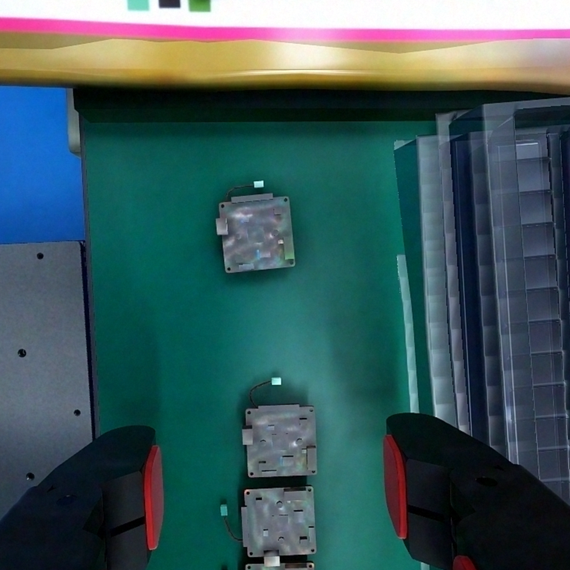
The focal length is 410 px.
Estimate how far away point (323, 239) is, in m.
0.235
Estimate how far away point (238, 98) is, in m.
0.212
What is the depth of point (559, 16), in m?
0.197
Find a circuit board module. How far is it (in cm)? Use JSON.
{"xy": [287, 518], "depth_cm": 22.3}
